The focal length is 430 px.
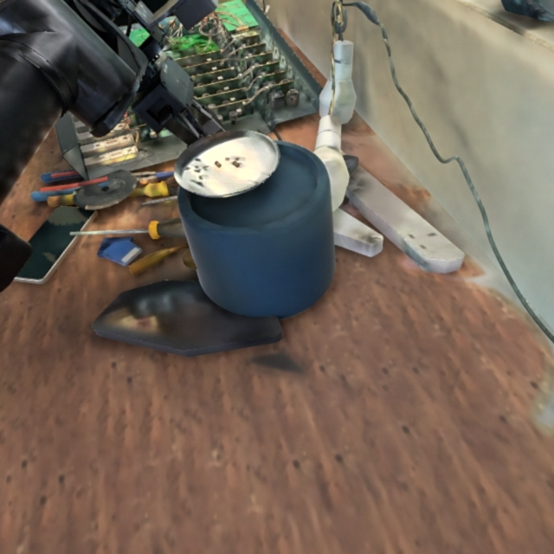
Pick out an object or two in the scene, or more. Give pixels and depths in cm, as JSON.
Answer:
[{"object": "dark grey slab", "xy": [174, 325], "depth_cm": 50.3}, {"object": "white power strip", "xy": [425, 241], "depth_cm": 53.4}]

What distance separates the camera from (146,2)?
1259mm

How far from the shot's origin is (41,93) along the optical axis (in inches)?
14.48

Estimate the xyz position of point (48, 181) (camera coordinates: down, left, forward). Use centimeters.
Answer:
(-16.6, 39.6, 73.9)

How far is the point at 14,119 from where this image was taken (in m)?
0.35

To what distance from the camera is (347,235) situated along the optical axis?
0.56 m

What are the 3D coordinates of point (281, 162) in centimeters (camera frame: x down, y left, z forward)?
(-13.3, -0.6, 49.5)

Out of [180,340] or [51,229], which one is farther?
[51,229]

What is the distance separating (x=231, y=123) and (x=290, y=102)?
114 mm

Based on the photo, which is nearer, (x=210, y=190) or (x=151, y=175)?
(x=210, y=190)

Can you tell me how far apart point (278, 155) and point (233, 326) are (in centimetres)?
20.0

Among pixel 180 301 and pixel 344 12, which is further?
pixel 344 12

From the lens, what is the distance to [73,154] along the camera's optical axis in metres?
0.71

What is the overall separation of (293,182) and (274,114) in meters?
0.36

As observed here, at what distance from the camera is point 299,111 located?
0.78m

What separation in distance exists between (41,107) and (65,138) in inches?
12.86

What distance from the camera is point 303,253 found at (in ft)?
1.46

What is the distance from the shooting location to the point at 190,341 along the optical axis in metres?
0.48
